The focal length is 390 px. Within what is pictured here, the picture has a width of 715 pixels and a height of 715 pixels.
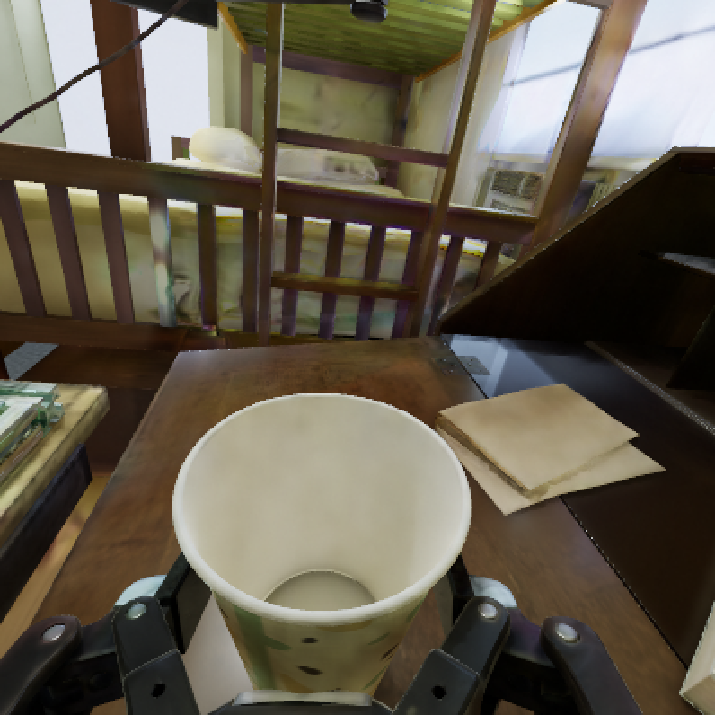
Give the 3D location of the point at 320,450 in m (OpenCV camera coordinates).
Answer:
(-0.016, 0.040, 0.168)

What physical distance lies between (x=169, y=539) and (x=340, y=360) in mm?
259

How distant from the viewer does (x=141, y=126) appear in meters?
0.800

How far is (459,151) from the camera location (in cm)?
81.7

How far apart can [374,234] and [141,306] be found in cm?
62.5

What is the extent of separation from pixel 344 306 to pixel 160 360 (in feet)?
2.095

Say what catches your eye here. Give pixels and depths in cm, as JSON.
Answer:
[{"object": "folded brown paper", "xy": [532, 450], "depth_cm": 31.0}, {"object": "patterned cup", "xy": [282, 498], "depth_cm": 17.3}]

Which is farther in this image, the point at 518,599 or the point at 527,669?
the point at 518,599

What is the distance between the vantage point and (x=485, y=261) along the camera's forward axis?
102.8 cm

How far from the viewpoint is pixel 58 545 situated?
1032mm

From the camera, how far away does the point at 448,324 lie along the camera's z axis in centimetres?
52.1

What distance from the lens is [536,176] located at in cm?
112.2

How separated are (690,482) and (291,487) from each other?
1.107ft

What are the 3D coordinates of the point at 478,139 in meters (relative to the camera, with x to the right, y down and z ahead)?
(0.482, -0.865, 1.568)

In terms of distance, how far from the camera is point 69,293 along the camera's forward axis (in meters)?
0.941

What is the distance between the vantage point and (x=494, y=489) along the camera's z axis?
0.943 feet

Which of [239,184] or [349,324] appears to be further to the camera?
[349,324]

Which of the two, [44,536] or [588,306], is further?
[588,306]
